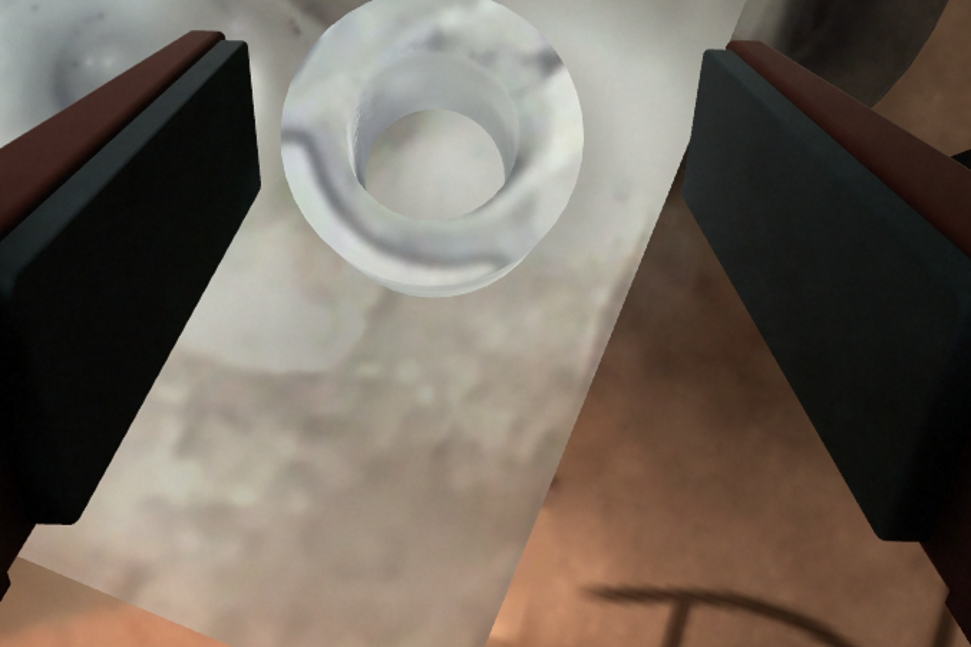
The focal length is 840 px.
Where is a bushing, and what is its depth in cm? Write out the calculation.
Pixel: (542, 131)
Edges: (321, 37), (543, 237)
Apparent size = √((543 - 321)² + (237 - 37)²) = 299 px
Actual size ≈ 3.8 cm
Depth = focal length × actual size / apparent size = 840 × 3.8 / 299 = 10.7 cm
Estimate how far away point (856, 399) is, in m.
0.06
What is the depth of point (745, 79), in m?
0.09
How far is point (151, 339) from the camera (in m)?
0.07
